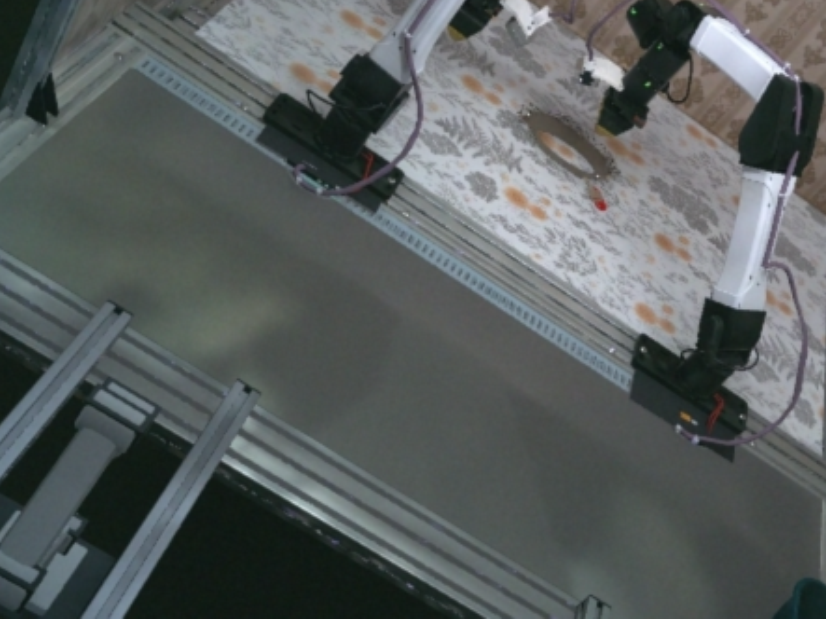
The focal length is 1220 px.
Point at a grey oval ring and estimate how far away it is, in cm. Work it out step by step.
Position in the image: (597, 161)
Endpoints: (522, 106), (609, 176)
Apparent size = √((609 − 522)² + (176 − 106)²) = 112 px
True size ≈ 18.5 cm
Depth = focal length × true size ÷ apparent size = 1220 × 18.5 ÷ 112 = 201.5 cm
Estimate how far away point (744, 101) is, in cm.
237.3
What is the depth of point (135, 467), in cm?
209.1
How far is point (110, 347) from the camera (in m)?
1.241
